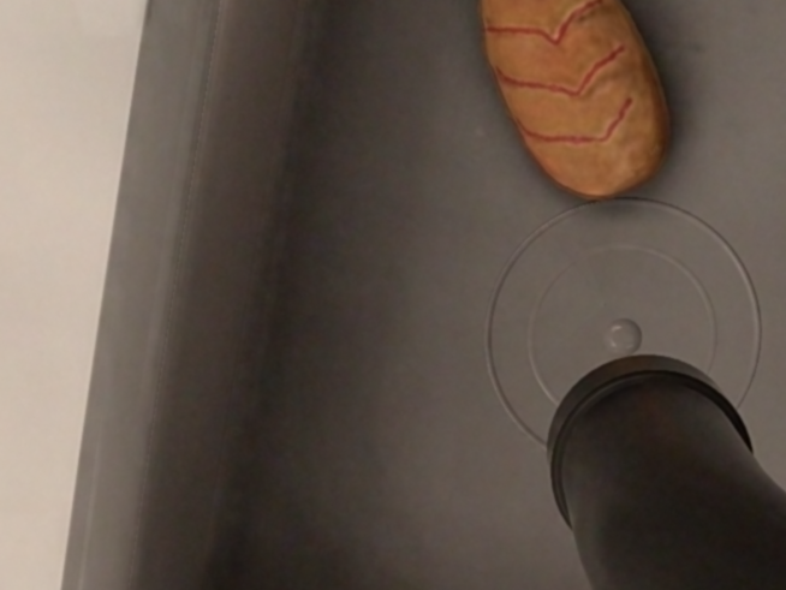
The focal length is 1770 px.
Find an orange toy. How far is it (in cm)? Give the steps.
Pixel: (566, 99)
Edge pixels: (491, 78), (634, 22)
Size in the image = √((634 - 491)² + (78 - 22)²) = 154 px
Real size ≈ 3.0 cm
Depth = focal length · real size / size in the image = 1770 · 3.0 / 154 = 34.5 cm
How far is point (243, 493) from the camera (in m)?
0.380
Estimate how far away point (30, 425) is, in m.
0.310
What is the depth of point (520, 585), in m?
0.388
